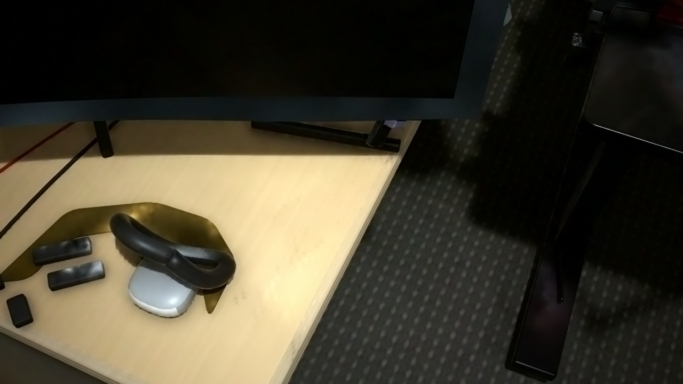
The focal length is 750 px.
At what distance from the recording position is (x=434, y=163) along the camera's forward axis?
170.2 cm

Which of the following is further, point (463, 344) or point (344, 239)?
point (463, 344)

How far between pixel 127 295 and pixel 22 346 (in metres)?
0.183

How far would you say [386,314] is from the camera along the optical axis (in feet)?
4.932

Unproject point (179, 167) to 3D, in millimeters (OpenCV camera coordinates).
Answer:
(-165, -25, 767)

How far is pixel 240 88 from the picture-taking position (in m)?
0.625

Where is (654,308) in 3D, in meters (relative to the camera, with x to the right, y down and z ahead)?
(0.636, 0.235, 1.524)

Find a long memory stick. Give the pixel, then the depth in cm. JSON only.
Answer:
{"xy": [84, 276], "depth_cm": 68.8}

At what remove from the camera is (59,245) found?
27.73 inches

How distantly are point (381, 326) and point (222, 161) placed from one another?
802 millimetres

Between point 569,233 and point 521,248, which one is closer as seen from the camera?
point 569,233

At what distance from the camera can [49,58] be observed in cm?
59.4

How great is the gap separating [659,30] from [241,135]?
0.517m

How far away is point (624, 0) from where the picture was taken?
35.50 inches

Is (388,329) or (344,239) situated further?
(388,329)

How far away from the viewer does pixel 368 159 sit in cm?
77.8

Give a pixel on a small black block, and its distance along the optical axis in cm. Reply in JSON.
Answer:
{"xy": [18, 303], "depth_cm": 67.3}

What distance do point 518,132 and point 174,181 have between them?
1162 mm

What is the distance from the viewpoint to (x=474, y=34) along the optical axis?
580 millimetres
